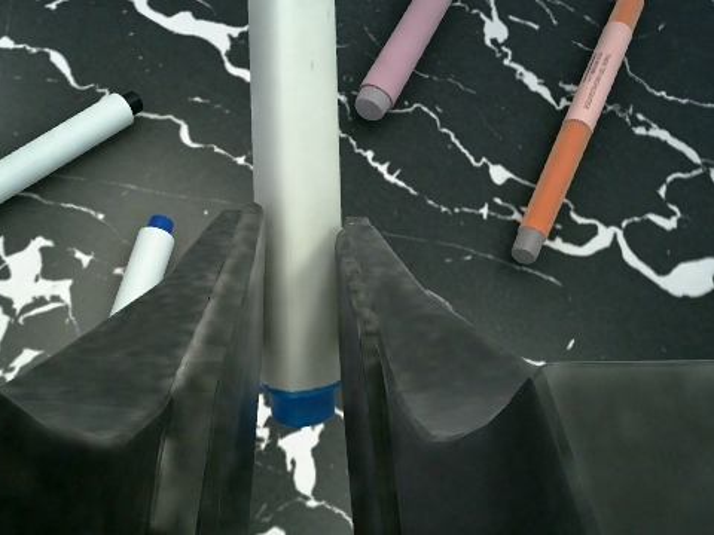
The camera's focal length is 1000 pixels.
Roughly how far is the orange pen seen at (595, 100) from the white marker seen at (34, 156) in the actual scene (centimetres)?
18 centimetres
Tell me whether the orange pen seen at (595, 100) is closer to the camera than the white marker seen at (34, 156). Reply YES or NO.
NO
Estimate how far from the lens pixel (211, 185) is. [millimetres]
283 millimetres
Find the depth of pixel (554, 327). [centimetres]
30 centimetres
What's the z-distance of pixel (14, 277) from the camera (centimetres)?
25 centimetres
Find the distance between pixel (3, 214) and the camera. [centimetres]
26 centimetres
